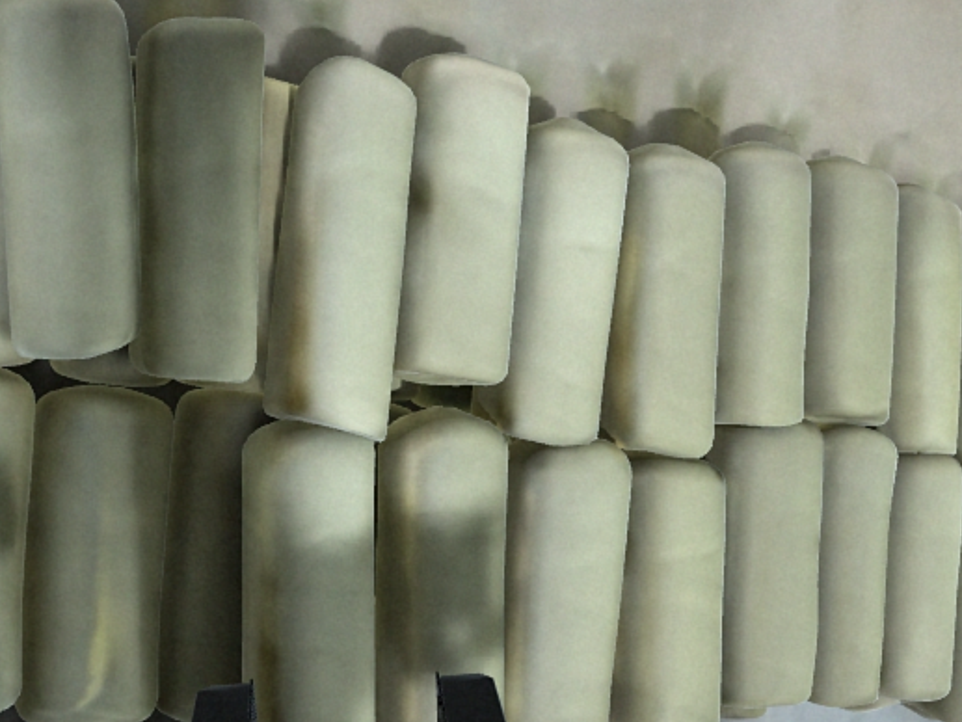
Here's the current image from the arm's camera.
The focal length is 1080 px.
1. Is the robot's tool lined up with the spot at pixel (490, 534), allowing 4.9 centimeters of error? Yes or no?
Yes.
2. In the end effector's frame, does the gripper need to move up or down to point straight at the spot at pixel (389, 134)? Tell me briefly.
You'd move up.
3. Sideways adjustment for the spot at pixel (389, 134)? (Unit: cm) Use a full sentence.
To be in line with the spot at pixel (389, 134), the fingertips should slide 1.0 centimeters right.
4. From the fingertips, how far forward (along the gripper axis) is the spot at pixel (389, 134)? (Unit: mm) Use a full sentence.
Along the gripper's pointing direction, the spot at pixel (389, 134) lies ahead of the fingertips by 61 millimeters.
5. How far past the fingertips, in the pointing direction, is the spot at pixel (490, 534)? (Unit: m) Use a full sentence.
In the gripper's forward direction, the gap from the tips to the spot at pixel (490, 534) measures 0.041 meters.
